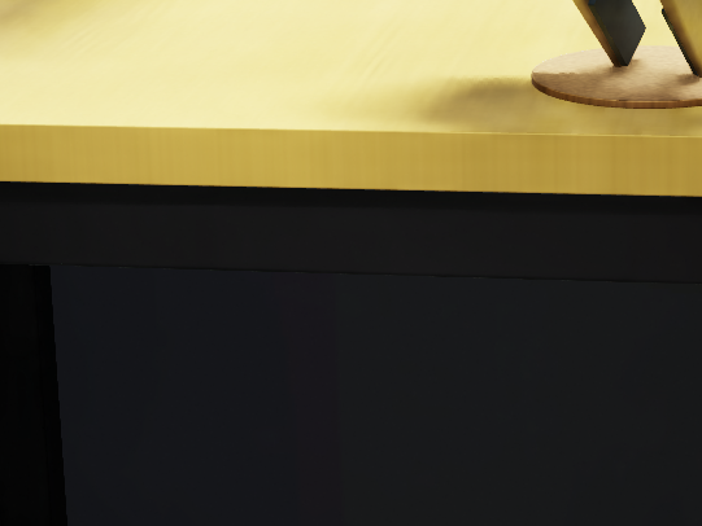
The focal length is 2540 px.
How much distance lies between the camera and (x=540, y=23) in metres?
1.191

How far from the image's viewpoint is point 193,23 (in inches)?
47.75

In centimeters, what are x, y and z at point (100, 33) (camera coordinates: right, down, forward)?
(-11.8, -10.8, 119.9)

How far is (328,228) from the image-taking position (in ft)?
3.413

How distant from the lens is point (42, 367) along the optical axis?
1.823 m

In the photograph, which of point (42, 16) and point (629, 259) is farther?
point (42, 16)

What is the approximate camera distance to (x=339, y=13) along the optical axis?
1.226 m

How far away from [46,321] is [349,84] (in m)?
0.783

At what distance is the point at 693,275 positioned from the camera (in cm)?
101.7

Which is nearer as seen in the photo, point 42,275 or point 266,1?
point 266,1

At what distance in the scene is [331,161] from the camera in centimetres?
101.9

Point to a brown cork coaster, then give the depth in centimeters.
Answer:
(597, 86), 105.6 centimeters

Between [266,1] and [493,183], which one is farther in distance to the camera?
[266,1]

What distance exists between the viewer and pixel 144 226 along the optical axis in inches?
41.55

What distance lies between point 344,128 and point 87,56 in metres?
0.185

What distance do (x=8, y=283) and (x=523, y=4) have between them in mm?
670

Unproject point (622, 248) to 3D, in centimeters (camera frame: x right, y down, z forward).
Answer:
(10.9, -0.6, 101.9)

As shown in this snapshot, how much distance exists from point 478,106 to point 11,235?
0.203 meters
